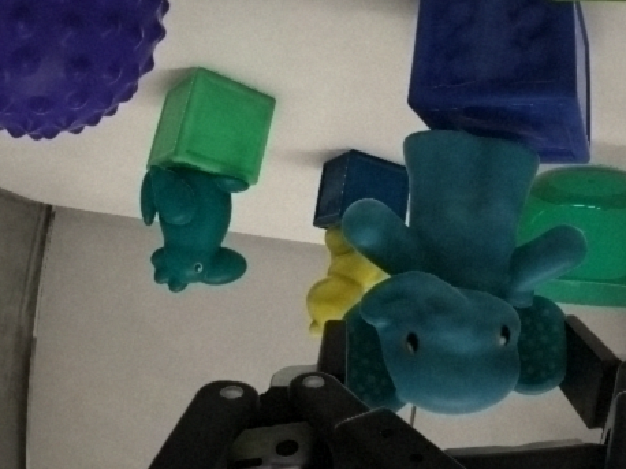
Q1. How far is the fingertip position from the dark teal animal toy at x=205, y=226?
A: 10.9 centimetres
B: 24.5 centimetres
C: 16.4 centimetres
A1. C

Q2. How far is the fingertip position from the green block at x=223, y=107?
A: 33.0 centimetres
B: 18.6 centimetres
A2. B

